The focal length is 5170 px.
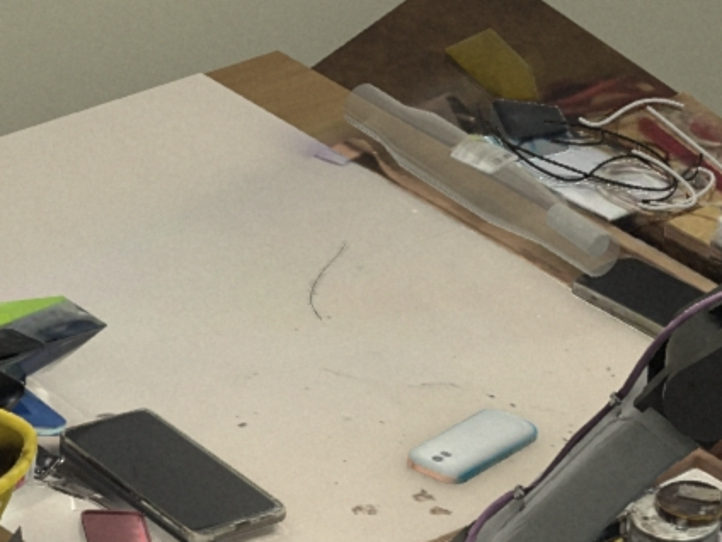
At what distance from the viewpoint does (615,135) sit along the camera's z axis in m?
4.62

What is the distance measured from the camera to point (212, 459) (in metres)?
4.10

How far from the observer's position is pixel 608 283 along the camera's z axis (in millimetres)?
4430

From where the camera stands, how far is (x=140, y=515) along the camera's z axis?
4037 mm

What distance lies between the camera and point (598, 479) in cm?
363.7

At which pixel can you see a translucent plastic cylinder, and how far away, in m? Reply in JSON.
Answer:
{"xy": [428, 154], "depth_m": 4.552}

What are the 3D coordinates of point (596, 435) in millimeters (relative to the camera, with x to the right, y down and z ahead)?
(166, 115, 3637)

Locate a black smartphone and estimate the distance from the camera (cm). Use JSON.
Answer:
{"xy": [116, 452], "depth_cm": 409.2}

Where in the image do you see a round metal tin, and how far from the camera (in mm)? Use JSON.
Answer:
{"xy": [668, 539], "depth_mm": 4056}

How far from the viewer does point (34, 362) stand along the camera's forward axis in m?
4.14

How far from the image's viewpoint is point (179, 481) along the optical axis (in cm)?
406.2

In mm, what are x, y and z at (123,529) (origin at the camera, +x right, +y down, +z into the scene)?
(-185, 201, 4020)

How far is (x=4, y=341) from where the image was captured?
13.374 ft
